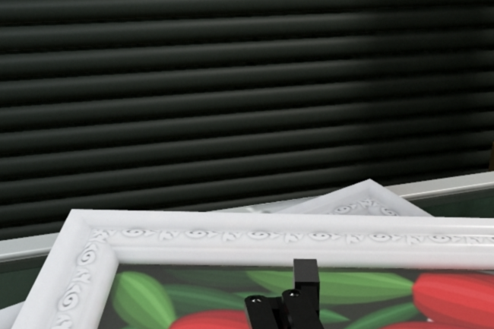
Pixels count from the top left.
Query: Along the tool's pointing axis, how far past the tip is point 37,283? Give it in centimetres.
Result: About 8.7 cm along the axis.
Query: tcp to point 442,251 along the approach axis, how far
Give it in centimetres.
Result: About 13.1 cm.
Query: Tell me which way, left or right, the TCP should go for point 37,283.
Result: I'm going with left.
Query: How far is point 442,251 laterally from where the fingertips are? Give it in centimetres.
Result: 4.1 cm right.
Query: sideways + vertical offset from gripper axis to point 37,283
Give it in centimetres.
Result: The gripper should go 14.5 cm left and 3.4 cm down.
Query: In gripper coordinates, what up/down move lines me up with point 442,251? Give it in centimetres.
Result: The gripper's vertical error to point 442,251, expressed in its own frame, is 3.9 cm down.
